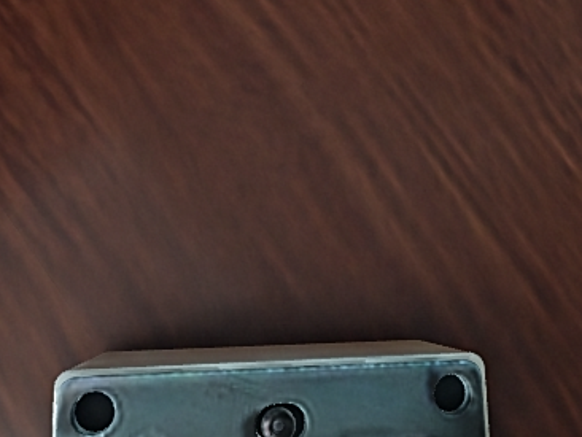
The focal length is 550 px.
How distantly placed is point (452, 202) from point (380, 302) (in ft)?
0.116

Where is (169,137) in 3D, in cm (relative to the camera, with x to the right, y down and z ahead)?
(-3.2, -2.2, 14.7)

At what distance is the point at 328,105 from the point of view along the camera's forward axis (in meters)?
0.154

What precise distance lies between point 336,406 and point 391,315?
0.149ft

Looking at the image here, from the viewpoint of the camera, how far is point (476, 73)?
16.1cm

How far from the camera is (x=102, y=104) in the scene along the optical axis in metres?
0.146

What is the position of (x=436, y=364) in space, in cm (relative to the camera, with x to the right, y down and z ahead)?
(3.0, 3.0, 11.2)

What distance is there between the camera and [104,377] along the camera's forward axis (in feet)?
0.342

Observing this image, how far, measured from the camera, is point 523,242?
15.6 centimetres

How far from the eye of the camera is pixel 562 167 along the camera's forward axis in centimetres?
16.0

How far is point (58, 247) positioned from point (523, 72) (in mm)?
141

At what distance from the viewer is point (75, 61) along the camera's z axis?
147 millimetres

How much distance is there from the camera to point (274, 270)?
146mm

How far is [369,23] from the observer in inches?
6.24

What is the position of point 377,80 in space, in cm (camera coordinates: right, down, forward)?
(2.5, -4.0, 15.7)
